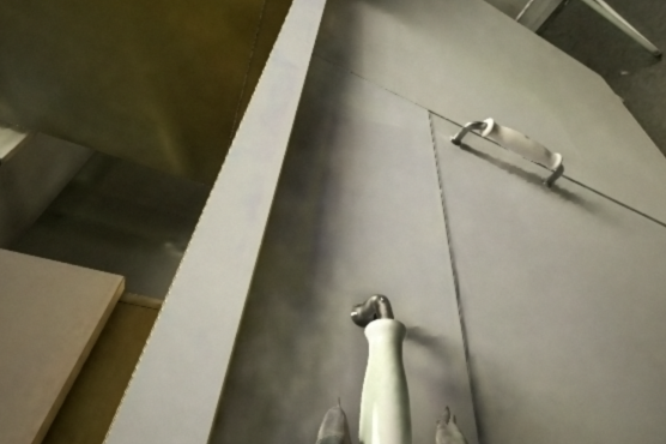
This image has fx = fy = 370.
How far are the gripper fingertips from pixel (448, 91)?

37.2 centimetres.

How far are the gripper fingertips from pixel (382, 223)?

12.3 centimetres.

